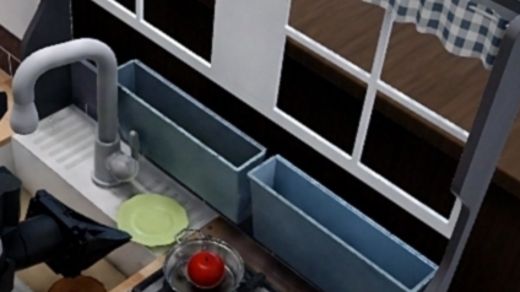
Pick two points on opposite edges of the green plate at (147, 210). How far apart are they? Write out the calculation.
Real size ≈ 9.7 cm
Edge pixels: (116, 220), (188, 220)
Size in pixels = 188 - 116 = 72 px
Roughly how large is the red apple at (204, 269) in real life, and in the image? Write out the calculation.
Real size ≈ 4.7 cm
Edge pixels: (186, 269), (225, 269)
Size in pixels = 225 - 186 = 39 px
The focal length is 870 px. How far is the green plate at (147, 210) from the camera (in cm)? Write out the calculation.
Distance from the camera = focal length × real size / size in pixels = 870 × 9.7 / 72 = 117.2 cm
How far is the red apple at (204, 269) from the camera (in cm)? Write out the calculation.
Distance from the camera = focal length × real size / size in pixels = 870 × 4.7 / 39 = 104.8 cm
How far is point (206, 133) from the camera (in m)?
1.133
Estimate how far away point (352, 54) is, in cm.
113.0
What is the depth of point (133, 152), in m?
1.182
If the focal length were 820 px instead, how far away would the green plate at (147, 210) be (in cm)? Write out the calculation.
Distance from the camera = focal length × real size / size in pixels = 820 × 9.7 / 72 = 110.5 cm
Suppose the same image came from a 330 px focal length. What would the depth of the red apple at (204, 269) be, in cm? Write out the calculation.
Distance from the camera = focal length × real size / size in pixels = 330 × 4.7 / 39 = 39.8 cm
